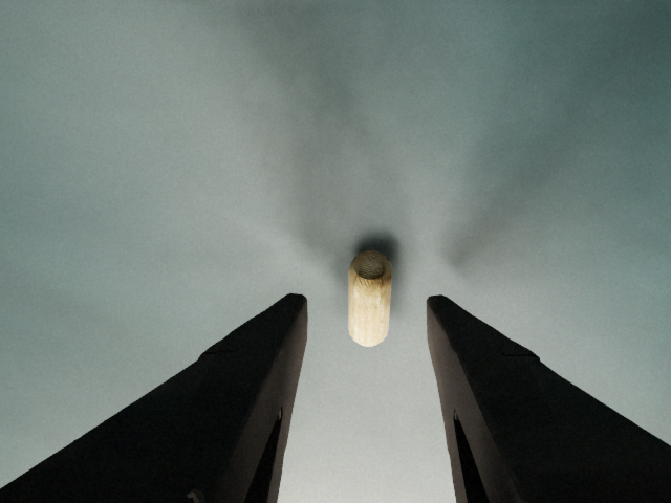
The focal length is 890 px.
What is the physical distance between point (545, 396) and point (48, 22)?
0.084 metres

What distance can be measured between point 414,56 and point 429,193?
0.031m

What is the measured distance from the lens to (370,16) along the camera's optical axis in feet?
0.389

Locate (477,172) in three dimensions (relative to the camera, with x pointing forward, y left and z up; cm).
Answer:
(14.4, -2.3, 1.3)

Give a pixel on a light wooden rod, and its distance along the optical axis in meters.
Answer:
[371, 271], 0.160 meters

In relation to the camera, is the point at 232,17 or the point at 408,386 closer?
the point at 232,17

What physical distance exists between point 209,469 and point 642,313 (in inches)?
4.39

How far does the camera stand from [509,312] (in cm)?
18.0

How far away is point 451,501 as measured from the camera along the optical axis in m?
0.274

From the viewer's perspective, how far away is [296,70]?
0.127 meters

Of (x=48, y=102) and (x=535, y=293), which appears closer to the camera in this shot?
(x=48, y=102)

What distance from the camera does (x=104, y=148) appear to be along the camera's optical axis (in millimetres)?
142

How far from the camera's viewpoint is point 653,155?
140 mm

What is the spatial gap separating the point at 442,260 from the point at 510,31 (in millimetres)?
56

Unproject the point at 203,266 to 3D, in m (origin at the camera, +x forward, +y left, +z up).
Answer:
(0.169, 0.025, -0.003)

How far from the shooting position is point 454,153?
14.1 centimetres

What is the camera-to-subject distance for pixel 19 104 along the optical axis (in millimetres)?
134

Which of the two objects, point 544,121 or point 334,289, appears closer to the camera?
point 544,121
